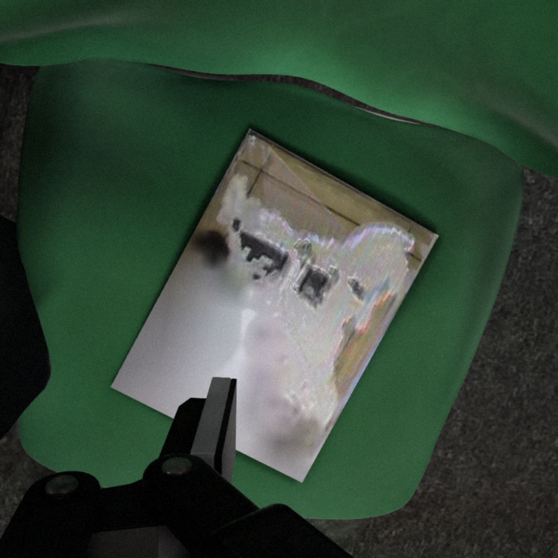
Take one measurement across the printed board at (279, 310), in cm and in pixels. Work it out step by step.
Real span ≈ 21.7 cm
Edge pixels: (180, 257), (369, 359)
Apparent span = √((369 − 180)² + (359 − 257)²) = 215 px
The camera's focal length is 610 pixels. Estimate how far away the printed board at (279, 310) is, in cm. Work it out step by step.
Distance from the camera = focal length × real span / apparent span = 610 × 21.7 / 215 = 61.6 cm
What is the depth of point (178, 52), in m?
0.500
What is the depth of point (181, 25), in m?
0.439
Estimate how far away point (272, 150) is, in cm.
59.0
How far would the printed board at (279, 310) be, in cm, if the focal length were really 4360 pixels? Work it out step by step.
Distance from the camera = focal length × real span / apparent span = 4360 × 21.7 / 215 = 440.1 cm
